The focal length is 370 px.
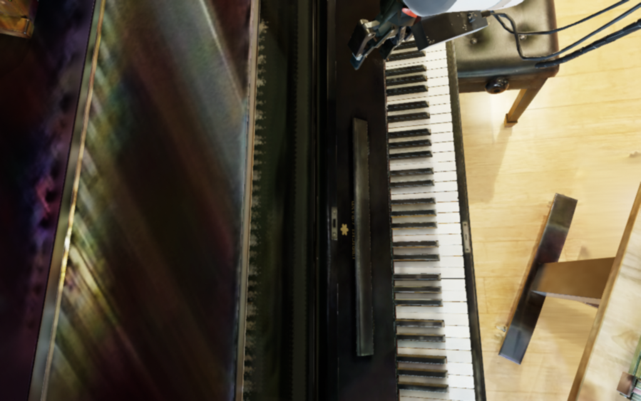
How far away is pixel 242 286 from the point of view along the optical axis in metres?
0.307

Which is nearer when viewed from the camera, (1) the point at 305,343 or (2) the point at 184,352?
(2) the point at 184,352

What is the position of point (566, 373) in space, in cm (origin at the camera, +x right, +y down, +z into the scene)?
(88.7, 62.5, 133.8)

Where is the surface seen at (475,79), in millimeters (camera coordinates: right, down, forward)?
(493, -383, 1179)

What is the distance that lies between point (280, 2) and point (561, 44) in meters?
1.523

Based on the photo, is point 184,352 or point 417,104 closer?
point 184,352

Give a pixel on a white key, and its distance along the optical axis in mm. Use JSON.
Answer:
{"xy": [455, 367], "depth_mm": 749}

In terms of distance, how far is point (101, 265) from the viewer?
0.335 metres

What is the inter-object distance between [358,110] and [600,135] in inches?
49.59

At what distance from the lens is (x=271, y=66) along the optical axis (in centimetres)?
54.9

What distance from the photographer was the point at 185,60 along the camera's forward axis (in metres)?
0.363

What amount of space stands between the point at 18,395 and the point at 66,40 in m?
0.358

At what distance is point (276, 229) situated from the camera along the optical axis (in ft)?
1.754

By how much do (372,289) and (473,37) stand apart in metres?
0.917

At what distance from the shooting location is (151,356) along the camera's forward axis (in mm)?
305

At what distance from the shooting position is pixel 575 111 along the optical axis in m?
1.525

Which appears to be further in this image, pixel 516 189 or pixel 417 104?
pixel 516 189

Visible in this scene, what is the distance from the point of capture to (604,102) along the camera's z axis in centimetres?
150.9
